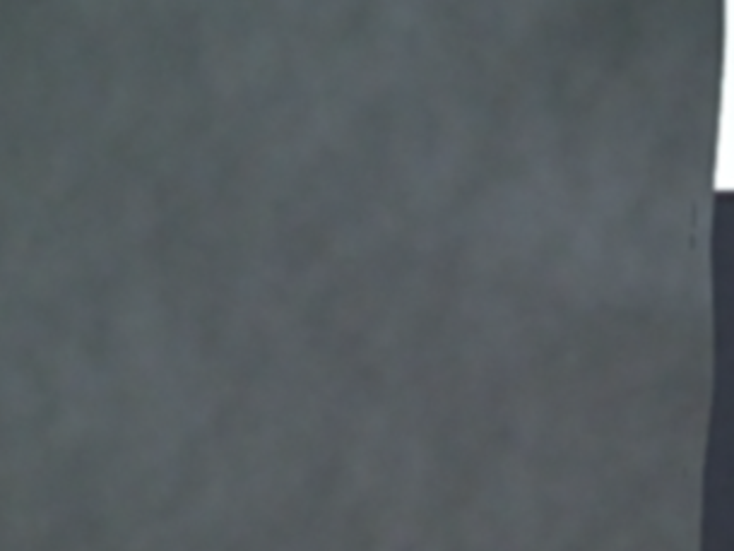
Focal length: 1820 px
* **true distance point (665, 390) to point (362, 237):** 0.01 m.
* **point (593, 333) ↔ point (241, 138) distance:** 0.01 m.
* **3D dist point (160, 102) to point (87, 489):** 0.01 m.
